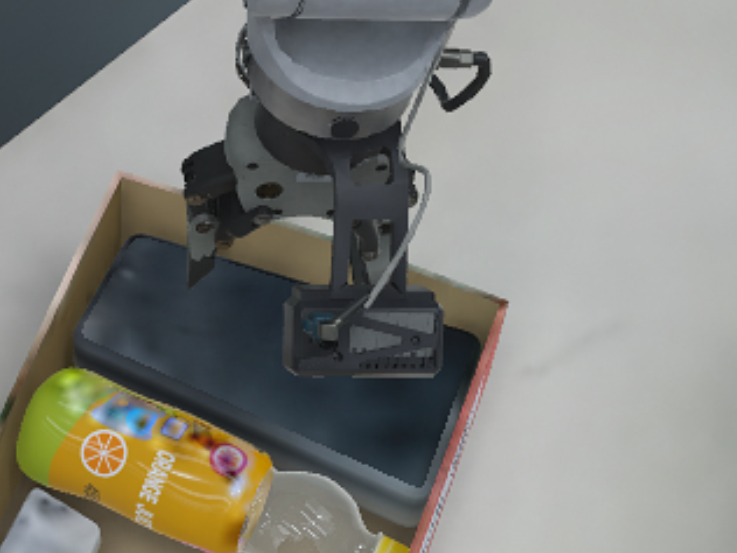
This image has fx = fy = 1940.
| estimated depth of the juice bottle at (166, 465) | 100 centimeters |
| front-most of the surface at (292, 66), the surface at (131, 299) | the surface at (292, 66) |
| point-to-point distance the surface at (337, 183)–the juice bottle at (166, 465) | 23 centimeters |
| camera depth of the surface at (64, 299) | 104 centimeters |
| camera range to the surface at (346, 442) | 104 centimeters |
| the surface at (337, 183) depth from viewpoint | 84 centimeters |
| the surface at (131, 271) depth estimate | 108 centimeters |
